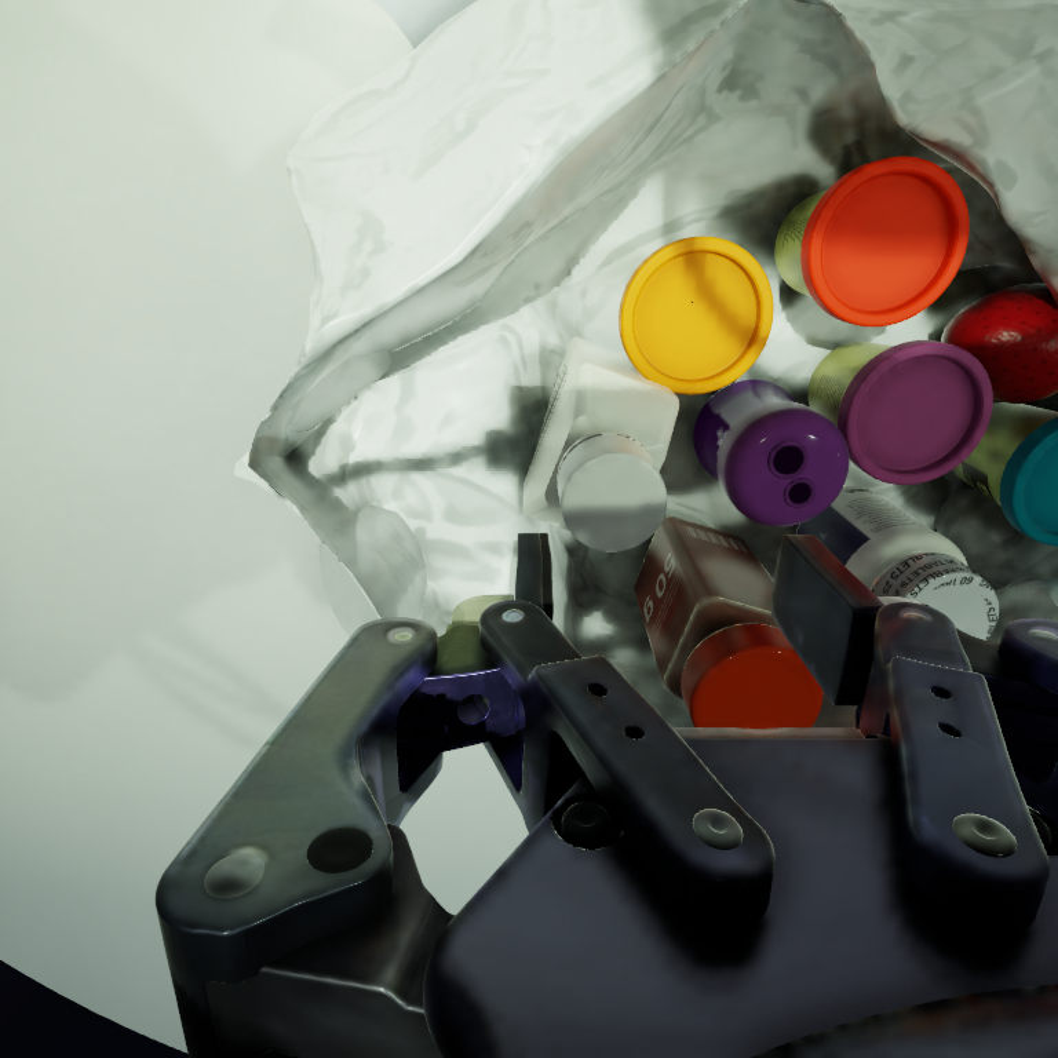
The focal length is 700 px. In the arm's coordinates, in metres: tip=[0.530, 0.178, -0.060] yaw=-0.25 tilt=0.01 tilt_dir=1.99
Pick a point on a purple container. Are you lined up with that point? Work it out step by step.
Purple container: at (768, 485)
Going straight down, the gripper lands at: (639, 522)
Gap right in the picture ≈ 0.054 m
Gap up in the picture ≈ -0.008 m, ignoring height (the point only appears above the landing spot because of the viewpoint)
Picture right, in the arm's axes = (cos(yaw), sin(yaw)) = (cos(-0.25), sin(-0.25)) = (0.969, -0.247)
Picture up, in the arm's axes = (-sin(yaw), cos(yaw)) = (0.247, 0.969)
Move = gap right * picture right + gap up * picture up = 0.054 * (0.969, -0.247) + (-0.008) * (0.247, 0.969) = (0.050, -0.021) m
New position = tip + move = (0.530, 0.178) + (0.050, -0.021) = (0.580, 0.157) m
Distance to move = sqrt(0.050^2 + (-0.021)^2) = 0.054 m
Lined up (within 0.02 m)? 0.054 >= 0.02, so no
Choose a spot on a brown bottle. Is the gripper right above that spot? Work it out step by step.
Brown bottle: at (726, 586)
Going straight down, the gripper lands at: (639, 522)
Gap right in the picture ≈ 0.041 m
Gap up in the picture ≈ -0.044 m
Picture right, in the arm's axes = (cos(yaw), sin(yaw)) = (cos(-0.25), sin(-0.25)) = (0.969, -0.247)
Picture up, in the arm's axes = (-sin(yaw), cos(yaw)) = (0.247, 0.969)
Move = gap right * picture right + gap up * picture up = 0.041 * (0.969, -0.247) + (-0.044) * (0.247, 0.969) = (0.029, -0.053) m
New position = tip + move = (0.530, 0.178) + (0.029, -0.053) = (0.559, 0.125) m
Distance to move = sqrt(0.029^2 + (-0.053)^2) = 0.060 m
Lined up (within 0.02 m)? 0.060 >= 0.02, so no
